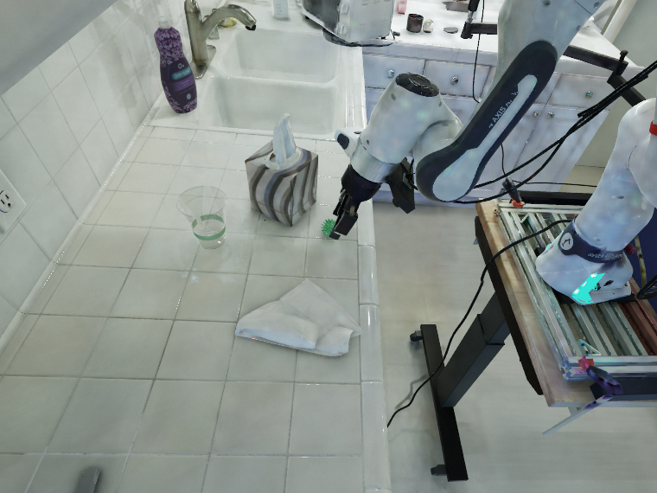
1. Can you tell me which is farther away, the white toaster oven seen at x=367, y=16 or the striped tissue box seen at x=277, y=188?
the white toaster oven
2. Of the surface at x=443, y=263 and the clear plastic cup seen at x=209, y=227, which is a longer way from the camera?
the surface at x=443, y=263
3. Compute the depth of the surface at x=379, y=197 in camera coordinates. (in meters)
2.34 m
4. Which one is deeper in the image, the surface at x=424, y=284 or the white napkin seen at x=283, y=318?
the surface at x=424, y=284
